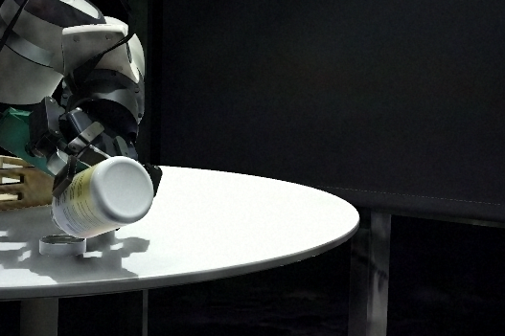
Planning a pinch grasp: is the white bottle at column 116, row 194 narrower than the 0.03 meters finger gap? no
